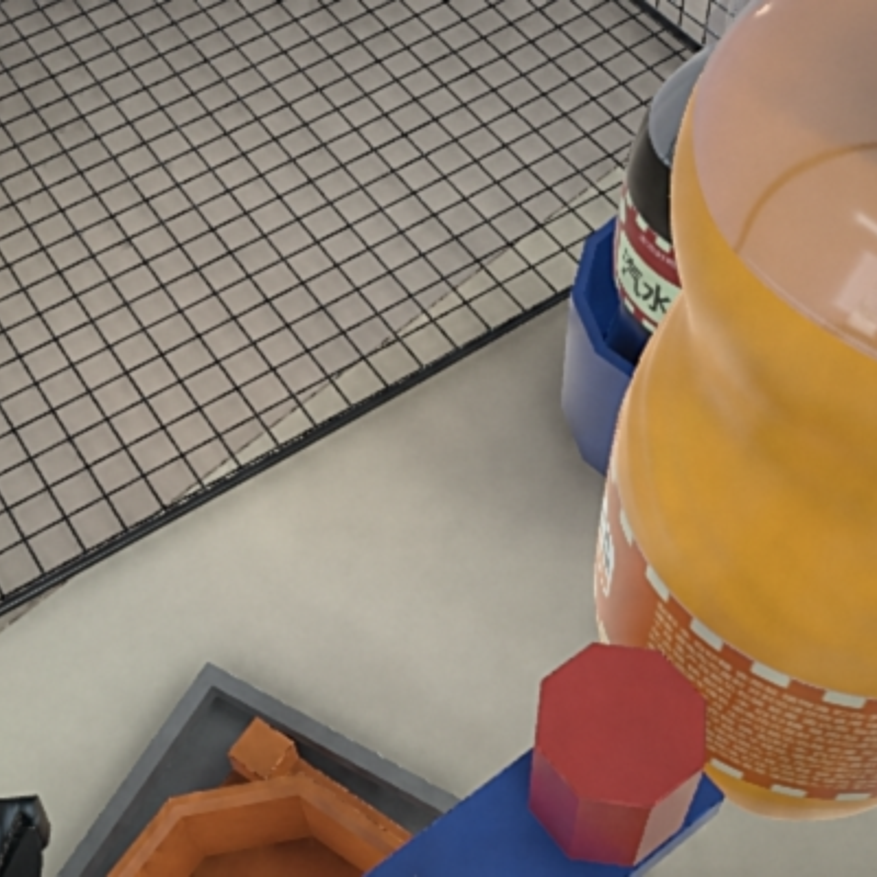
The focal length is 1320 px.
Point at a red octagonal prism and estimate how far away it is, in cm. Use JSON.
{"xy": [630, 715], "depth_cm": 13.4}
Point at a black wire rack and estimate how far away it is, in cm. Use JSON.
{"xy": [680, 36], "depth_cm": 47.5}
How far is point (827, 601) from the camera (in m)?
0.136
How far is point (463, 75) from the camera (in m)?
0.476
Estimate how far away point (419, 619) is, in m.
0.360
